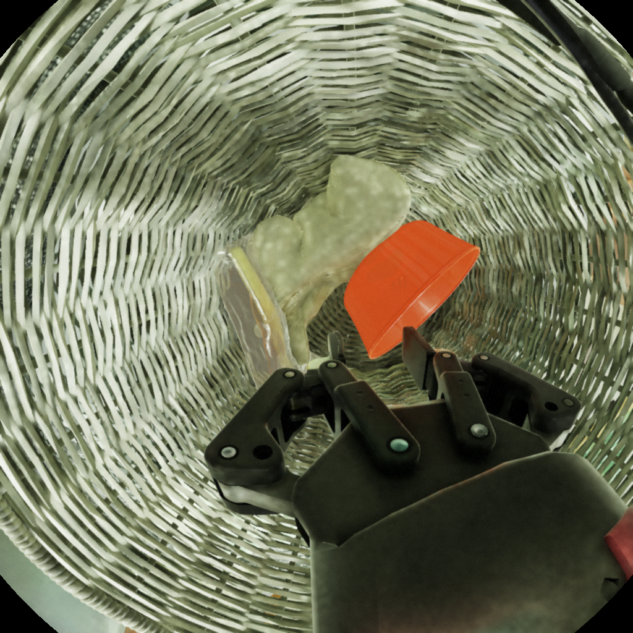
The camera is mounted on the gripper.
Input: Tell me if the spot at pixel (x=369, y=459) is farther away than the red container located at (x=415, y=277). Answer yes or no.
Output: No.
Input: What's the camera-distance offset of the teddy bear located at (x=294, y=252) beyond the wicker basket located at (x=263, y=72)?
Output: 4.5 in.
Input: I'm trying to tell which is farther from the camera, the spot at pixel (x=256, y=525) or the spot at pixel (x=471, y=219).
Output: The spot at pixel (x=471, y=219).
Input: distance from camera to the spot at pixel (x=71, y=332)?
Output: 3.0 in.
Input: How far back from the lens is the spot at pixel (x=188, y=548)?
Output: 3.7 in.
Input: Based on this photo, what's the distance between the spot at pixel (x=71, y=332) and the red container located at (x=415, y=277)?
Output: 6.7 in.
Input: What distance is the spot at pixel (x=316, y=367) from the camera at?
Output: 5.1 in.
